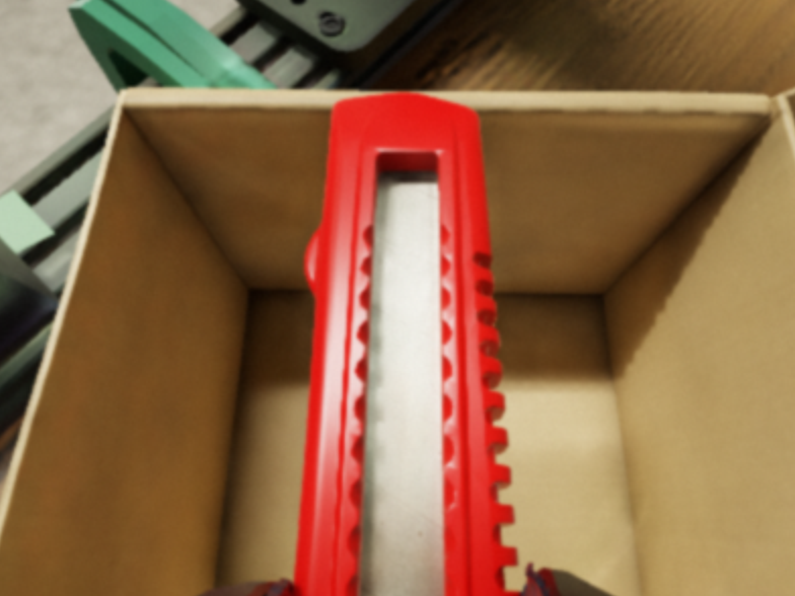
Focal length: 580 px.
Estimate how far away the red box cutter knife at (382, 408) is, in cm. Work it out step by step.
True span ≈ 2.4 cm
Endpoints: (308, 407), (504, 411)
Span in the image = √((504 - 308)² + (411 - 407)²) = 196 px
Depth = focal length · true span / span in the image = 580 · 2.4 / 196 = 7.1 cm
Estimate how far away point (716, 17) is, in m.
0.266
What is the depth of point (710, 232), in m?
0.142
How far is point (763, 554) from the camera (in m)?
0.121
